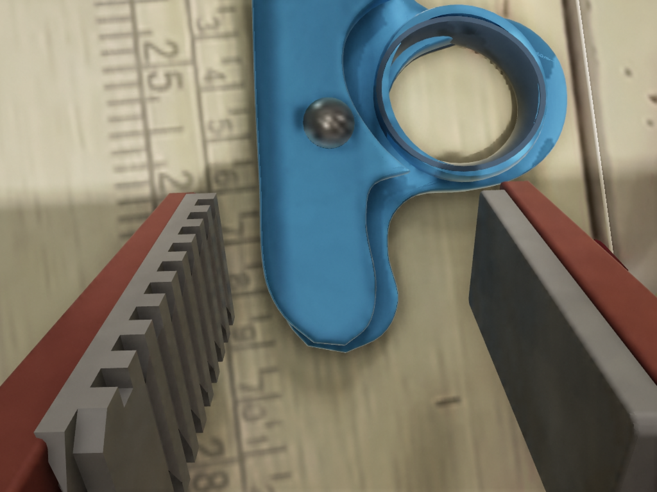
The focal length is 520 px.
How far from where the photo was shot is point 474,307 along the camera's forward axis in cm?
7.4

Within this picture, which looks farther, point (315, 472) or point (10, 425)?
point (315, 472)

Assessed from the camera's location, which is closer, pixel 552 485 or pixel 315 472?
pixel 552 485

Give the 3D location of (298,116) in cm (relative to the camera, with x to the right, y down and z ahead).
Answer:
(-0.5, -2.2, 8.9)

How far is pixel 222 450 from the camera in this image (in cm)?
9.7

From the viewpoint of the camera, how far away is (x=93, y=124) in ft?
0.319

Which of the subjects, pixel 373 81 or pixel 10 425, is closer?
pixel 10 425

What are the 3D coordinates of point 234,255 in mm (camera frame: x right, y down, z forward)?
(-18, 2, 98)

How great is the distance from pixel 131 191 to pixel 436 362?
6.6cm

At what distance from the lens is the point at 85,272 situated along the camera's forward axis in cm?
9.6

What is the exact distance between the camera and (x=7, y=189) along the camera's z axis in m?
0.095

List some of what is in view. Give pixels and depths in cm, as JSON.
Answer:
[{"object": "blue thread snips", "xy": [330, 52], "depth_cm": 8.9}]

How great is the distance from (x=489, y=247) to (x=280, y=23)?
0.053 metres

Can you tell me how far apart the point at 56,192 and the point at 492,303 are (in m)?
0.079

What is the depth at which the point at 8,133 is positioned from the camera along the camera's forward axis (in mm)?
96

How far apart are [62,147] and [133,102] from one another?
15 mm

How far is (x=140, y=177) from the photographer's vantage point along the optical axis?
0.097 m

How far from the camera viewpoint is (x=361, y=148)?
3.51 inches
